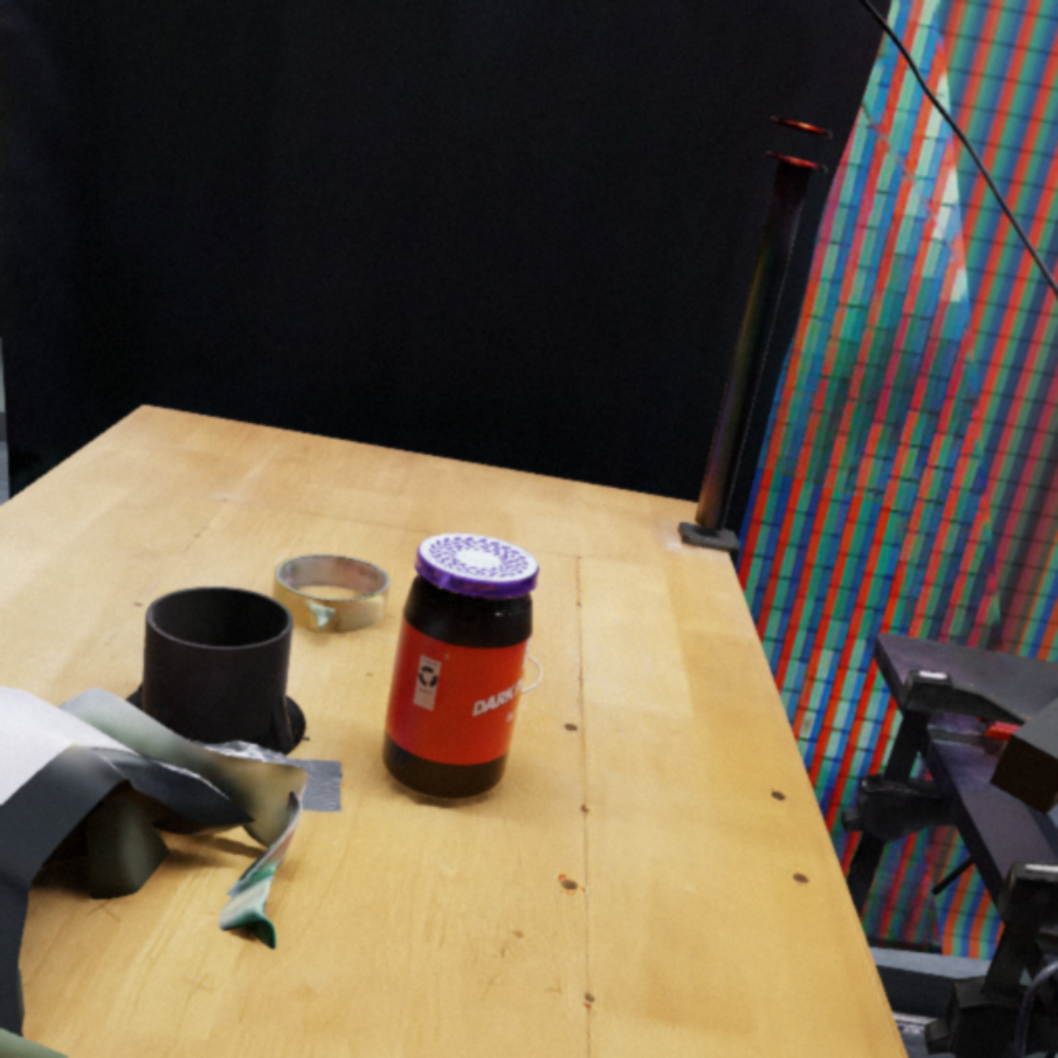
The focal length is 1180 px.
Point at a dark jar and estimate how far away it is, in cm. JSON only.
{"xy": [437, 647], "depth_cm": 60.8}
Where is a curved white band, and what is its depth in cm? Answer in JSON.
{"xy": [57, 779], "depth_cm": 47.8}
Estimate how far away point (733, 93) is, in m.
1.24
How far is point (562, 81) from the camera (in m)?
1.19
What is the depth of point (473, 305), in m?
1.26
